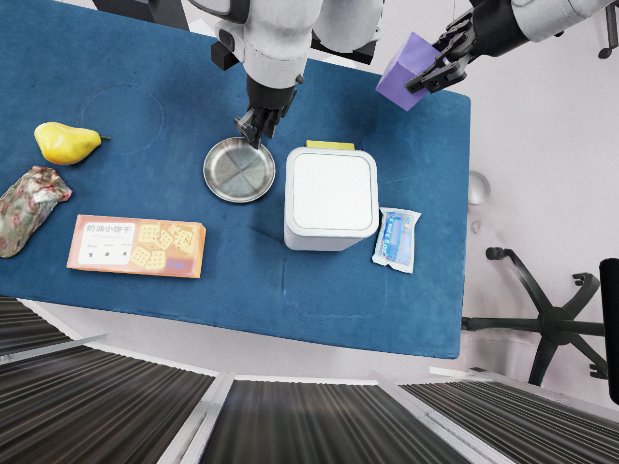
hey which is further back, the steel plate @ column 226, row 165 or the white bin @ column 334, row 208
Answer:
steel plate
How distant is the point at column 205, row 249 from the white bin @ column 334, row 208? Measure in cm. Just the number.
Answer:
27.4
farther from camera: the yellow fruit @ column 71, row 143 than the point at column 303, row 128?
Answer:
Nope.
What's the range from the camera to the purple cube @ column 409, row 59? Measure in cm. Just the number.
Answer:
47.2
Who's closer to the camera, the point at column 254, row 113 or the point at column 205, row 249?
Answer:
point at column 254, row 113
